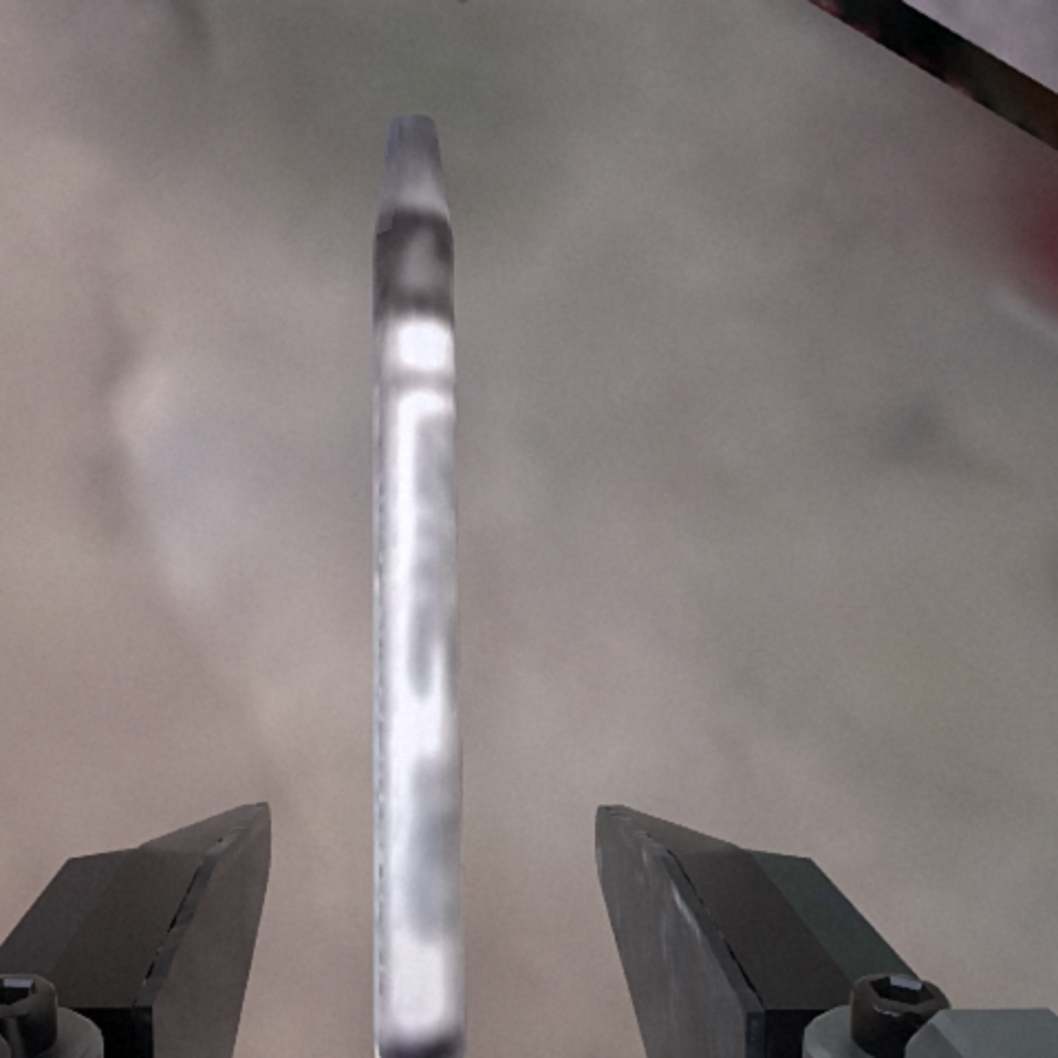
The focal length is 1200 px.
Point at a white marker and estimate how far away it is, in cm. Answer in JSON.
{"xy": [406, 514], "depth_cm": 14.2}
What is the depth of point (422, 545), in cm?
14.2
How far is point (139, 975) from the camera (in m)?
0.077
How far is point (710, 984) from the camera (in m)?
0.082
